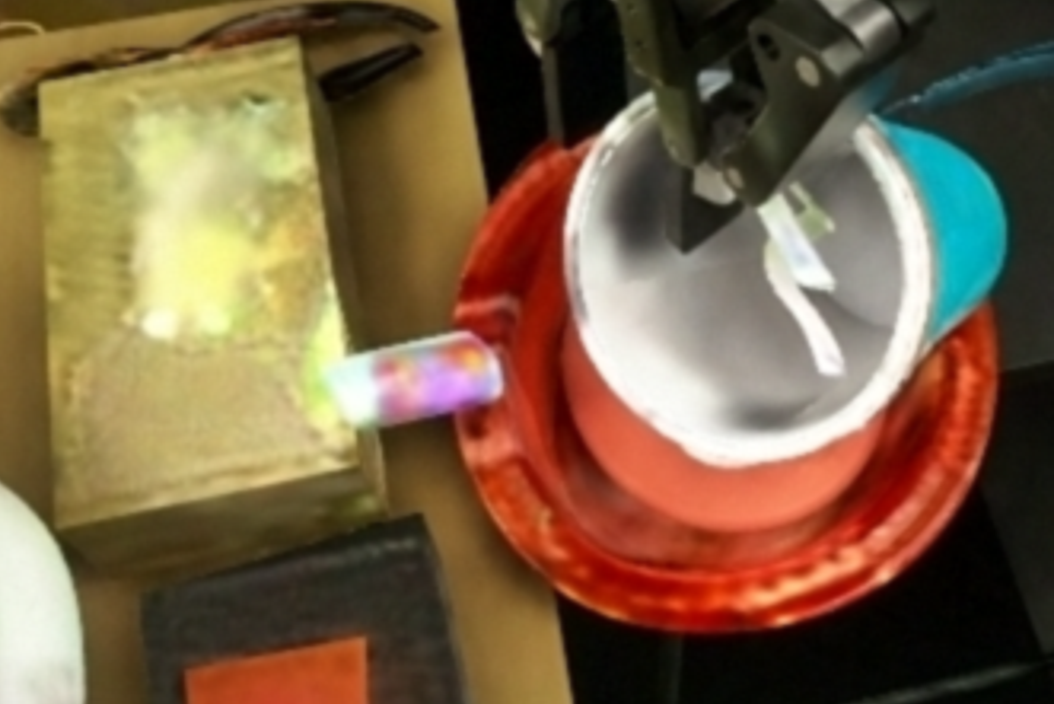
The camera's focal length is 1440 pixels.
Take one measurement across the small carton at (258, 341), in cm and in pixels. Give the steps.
Physical size: about 16.8 cm
Opposite edges: (205, 51), (295, 541)
Size in pixels = sqrt((295 - 205)^2 + (541 - 51)^2) = 498 px
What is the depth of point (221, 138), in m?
0.469
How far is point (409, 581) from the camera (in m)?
0.395
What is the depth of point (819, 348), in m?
0.330
